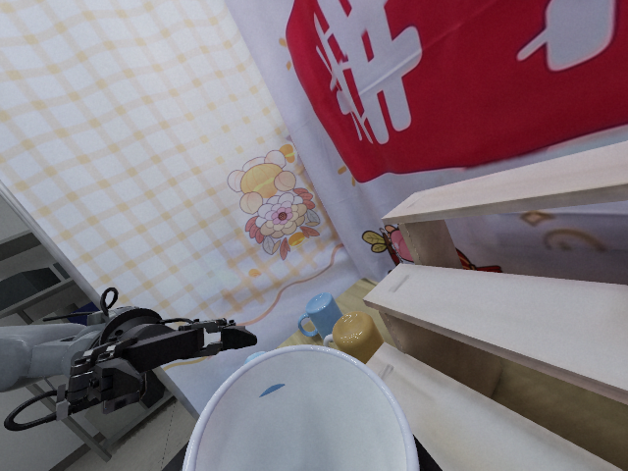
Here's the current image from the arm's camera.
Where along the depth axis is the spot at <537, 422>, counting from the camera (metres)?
Depth: 0.240 m.
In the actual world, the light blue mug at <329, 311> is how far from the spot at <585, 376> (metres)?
approx 0.433 m
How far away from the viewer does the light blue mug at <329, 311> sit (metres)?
The depth is 0.499 m.
